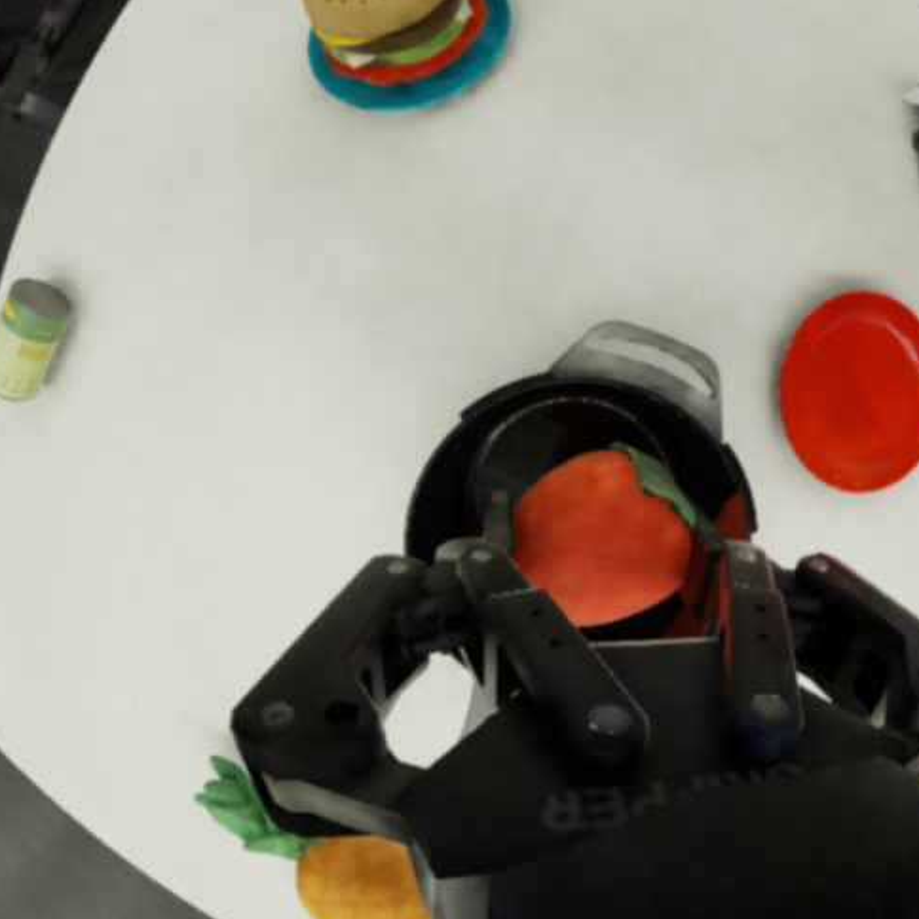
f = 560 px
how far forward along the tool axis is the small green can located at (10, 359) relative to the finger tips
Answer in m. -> 0.08
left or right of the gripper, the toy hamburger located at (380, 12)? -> left
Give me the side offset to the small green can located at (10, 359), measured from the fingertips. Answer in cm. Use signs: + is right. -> -31
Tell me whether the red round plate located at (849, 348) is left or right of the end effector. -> right
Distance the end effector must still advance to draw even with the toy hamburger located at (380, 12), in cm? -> 6
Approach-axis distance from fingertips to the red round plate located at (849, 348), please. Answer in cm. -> 7
